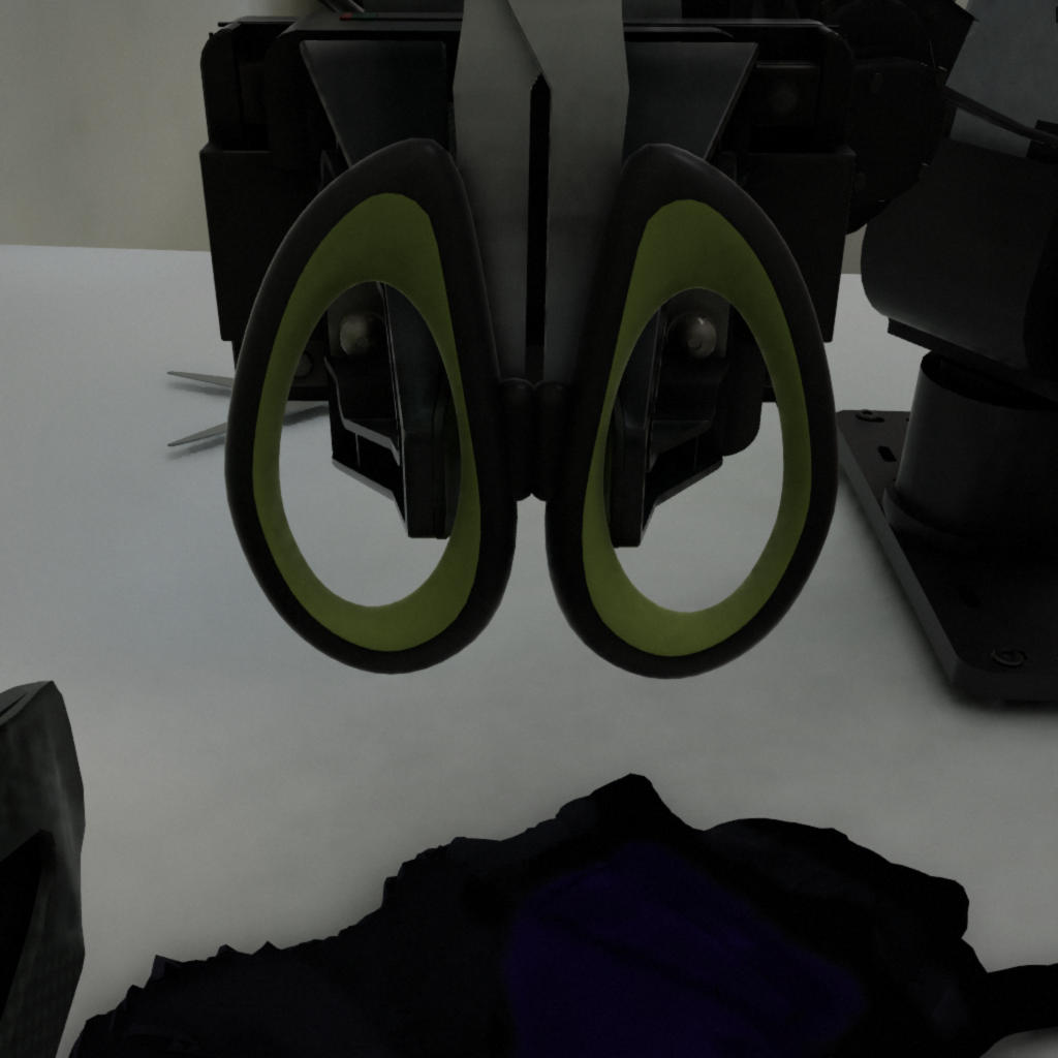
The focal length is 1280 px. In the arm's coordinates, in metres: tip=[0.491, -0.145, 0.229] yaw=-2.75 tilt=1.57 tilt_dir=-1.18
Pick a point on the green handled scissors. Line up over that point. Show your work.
Green handled scissors: at (605, 218)
Where the gripper would land: below the picture
Error right in the picture ≈ 0.002 m
Error up in the picture ≈ 0.048 m
Picture right, in the arm's axes = (cos(yaw), sin(yaw)) = (cos(-2.75), sin(-2.75)) = (-0.924, -0.382)
Picture up, in the arm's axes = (-sin(yaw), cos(yaw)) = (0.382, -0.924)
Move = error right × picture right + error up × picture up = 0.002 × (-0.924, -0.382) + 0.048 × (0.382, -0.924) = (0.016, -0.045) m
Target = tip + move = (0.491, -0.145) + (0.016, -0.045) = (0.507, -0.190) m
Length of the move = √(0.016² + (-0.045)²) = 0.048 m
Lined up before the move (within 0.02 m)? 0.048 ≥ 0.02, so no
